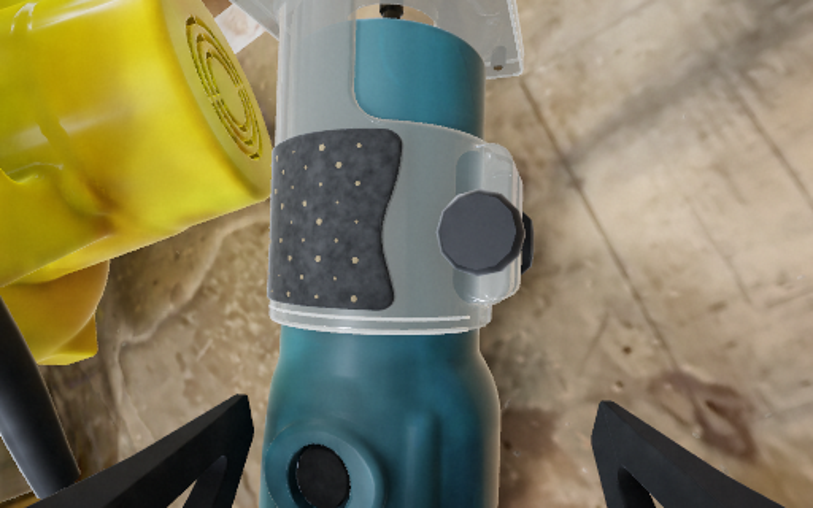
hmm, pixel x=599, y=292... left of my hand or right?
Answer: Right.
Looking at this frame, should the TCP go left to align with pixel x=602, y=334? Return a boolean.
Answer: False
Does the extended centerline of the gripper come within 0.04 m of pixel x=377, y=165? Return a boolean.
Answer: False
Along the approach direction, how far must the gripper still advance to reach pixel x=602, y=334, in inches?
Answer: 1.7 in.
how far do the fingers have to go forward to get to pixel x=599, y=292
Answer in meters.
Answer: 0.051 m.
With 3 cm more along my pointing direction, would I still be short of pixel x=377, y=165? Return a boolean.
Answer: False
